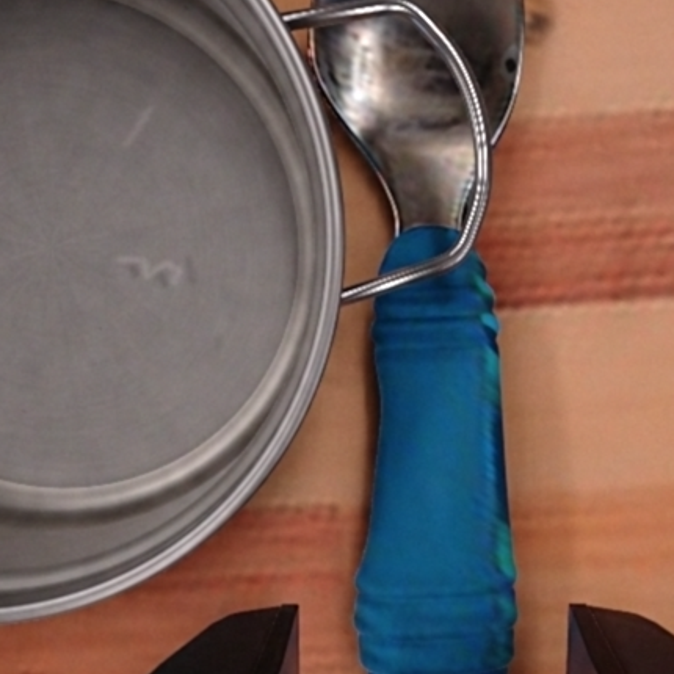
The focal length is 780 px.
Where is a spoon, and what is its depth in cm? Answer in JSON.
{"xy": [456, 608], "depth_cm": 11.8}
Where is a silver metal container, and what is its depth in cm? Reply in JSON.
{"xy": [3, 163], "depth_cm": 12.3}
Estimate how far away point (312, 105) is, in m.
0.093
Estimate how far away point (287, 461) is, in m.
0.130
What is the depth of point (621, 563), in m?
0.132
